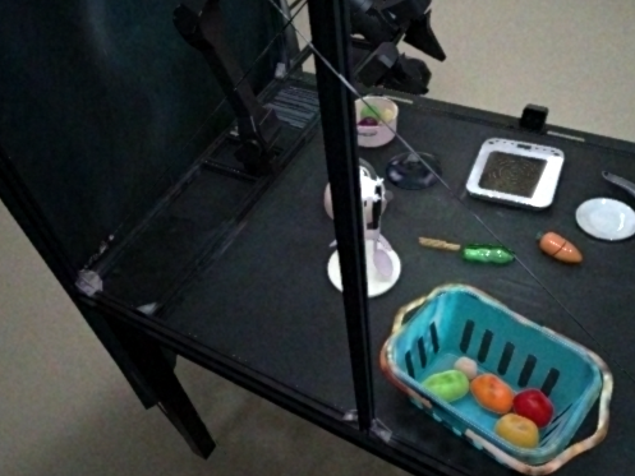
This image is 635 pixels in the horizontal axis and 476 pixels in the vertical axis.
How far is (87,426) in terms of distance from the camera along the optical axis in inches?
68.82

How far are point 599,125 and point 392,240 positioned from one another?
5.466 feet

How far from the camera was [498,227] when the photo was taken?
1.102m

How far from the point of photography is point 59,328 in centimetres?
200.4

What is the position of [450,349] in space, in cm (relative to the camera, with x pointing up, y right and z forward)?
(-17.3, 20.7, 93.7)

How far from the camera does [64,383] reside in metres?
1.856

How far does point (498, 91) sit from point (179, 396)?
1924 mm

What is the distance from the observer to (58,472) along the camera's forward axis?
166.1cm

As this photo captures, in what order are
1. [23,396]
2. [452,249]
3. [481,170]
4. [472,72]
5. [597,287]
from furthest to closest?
[472,72]
[23,396]
[481,170]
[452,249]
[597,287]

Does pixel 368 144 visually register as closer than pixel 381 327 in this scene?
No

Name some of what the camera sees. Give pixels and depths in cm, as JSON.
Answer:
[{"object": "white induction cooker", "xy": [534, 179], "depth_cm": 112.7}, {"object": "white round plate", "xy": [624, 222], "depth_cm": 107.5}, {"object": "red toy tomato", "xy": [530, 401], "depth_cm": 82.3}, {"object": "green toy vegetable", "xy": [482, 254], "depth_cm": 104.3}, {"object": "turquoise basket", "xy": [528, 334], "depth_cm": 82.1}]

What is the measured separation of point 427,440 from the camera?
0.852 meters

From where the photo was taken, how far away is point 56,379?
73.58 inches

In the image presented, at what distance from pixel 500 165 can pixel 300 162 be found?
0.405 m

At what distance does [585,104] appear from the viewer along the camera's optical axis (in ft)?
8.166

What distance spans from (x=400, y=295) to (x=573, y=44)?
7.398 feet

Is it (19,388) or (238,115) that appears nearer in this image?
(238,115)

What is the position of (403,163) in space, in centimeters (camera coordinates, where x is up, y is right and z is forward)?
(15.0, 17.3, 121.7)
